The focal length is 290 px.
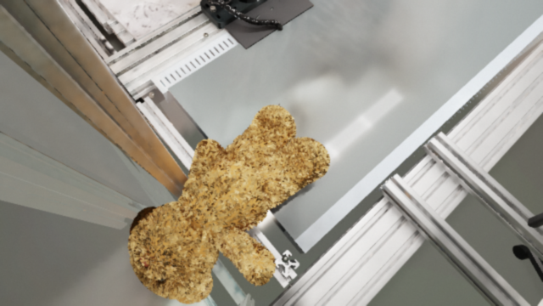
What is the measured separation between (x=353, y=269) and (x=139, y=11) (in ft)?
2.046

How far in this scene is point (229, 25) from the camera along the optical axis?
22.85 inches

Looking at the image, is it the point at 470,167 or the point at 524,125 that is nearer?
the point at 470,167

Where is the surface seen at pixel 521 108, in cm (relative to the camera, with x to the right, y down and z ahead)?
(47.4, -8.4, 55.6)

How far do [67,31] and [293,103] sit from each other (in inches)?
16.12

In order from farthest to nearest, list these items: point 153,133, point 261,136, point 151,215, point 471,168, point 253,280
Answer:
point 471,168 > point 261,136 > point 151,215 > point 253,280 > point 153,133

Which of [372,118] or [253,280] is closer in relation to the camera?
[253,280]

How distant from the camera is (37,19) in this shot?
0.141 m

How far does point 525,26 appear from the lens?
621 mm

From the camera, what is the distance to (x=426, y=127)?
1.724ft

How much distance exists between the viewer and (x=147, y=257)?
35.5 centimetres

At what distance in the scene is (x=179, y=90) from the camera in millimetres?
527

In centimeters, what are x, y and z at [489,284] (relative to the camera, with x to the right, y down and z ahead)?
(30.7, 18.4, 41.1)

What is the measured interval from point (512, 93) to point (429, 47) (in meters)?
0.180

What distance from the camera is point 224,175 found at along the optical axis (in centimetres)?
40.1

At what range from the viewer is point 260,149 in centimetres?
43.3

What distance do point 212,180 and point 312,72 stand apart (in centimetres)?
29.1
